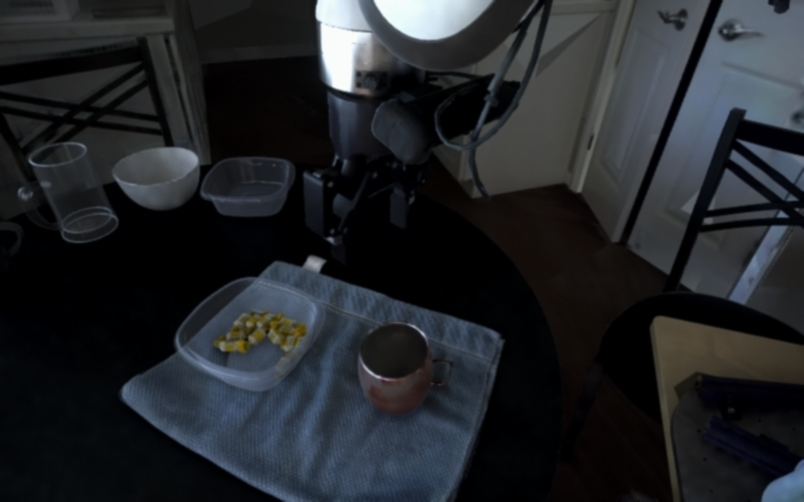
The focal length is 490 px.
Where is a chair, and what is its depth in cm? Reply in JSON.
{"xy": [619, 363], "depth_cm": 108.1}
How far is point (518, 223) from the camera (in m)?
2.31
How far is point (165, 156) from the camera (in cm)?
103.3
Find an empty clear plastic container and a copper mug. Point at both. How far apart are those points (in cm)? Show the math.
Empty clear plastic container: at (248, 195), depth: about 103.4 cm
Copper mug: at (407, 373), depth: about 66.2 cm
Difference in the image plane: about 44.1 cm
Depth difference = 103.4 - 66.2 = 37.2 cm
Total distance = sqrt(difference in the image plane^2 + depth difference^2) = sqrt(44.1^2 + 37.2^2) = 57.7 cm
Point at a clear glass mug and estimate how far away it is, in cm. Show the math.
Position in the image: (75, 177)
Opposite edges: (41, 148), (83, 242)
Size in pixels = sqrt((83 - 41)^2 + (242 - 148)^2) = 103 px
True size: about 17.4 cm
Distance from the camera = focal length * true size / size in pixels = 490 * 17.4 / 103 = 82.8 cm
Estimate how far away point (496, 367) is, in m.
0.69
